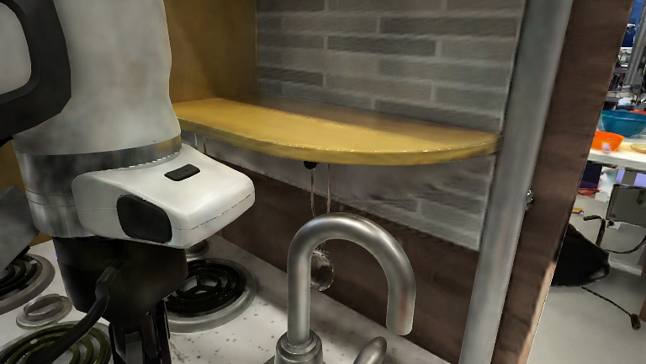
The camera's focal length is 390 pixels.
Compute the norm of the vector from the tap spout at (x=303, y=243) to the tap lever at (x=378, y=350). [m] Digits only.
0.130
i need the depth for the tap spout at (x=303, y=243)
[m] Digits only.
0.282
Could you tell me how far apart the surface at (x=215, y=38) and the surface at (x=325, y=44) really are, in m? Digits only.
0.107
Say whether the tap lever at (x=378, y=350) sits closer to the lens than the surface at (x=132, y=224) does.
no
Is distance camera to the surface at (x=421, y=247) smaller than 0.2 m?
no
